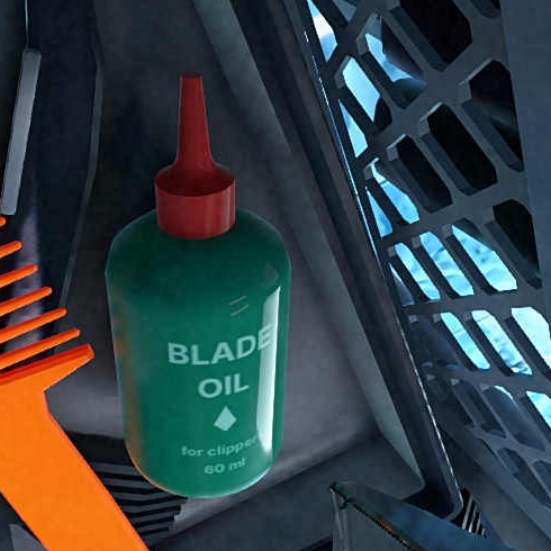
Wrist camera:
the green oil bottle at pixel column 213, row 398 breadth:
4cm
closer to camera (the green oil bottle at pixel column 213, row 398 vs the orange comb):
the green oil bottle
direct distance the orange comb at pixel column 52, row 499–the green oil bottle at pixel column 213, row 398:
7cm
